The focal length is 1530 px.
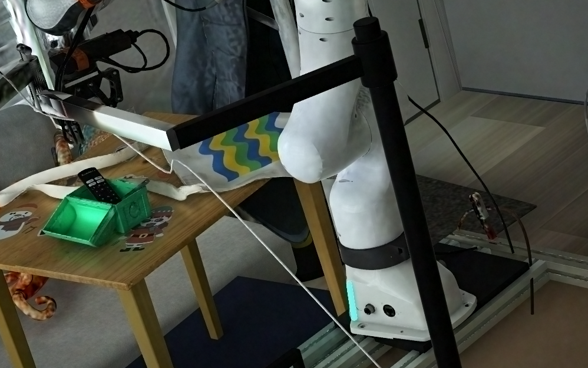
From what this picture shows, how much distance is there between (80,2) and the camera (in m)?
2.398

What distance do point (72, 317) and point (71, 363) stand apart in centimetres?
20.8

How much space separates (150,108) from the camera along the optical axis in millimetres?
4430

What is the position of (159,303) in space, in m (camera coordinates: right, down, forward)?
(-0.315, 0.279, 3.567)

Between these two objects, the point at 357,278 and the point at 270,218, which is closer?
the point at 357,278

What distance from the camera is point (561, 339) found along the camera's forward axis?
2.429 meters

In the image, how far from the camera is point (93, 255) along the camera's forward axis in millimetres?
2638

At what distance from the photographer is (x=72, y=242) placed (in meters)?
2.708

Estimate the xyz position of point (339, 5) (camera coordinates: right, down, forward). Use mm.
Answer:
(67, -264, 2258)

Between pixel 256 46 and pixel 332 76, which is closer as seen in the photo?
pixel 332 76

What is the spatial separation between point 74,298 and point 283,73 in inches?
32.86

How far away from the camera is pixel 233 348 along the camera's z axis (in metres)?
3.301

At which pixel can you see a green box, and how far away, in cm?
(84, 226), 272.8 cm

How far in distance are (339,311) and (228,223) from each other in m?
0.866

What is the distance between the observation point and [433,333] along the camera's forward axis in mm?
2024

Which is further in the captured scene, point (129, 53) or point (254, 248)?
point (129, 53)

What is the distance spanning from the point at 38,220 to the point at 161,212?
0.262m

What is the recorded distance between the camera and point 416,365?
2.394 meters
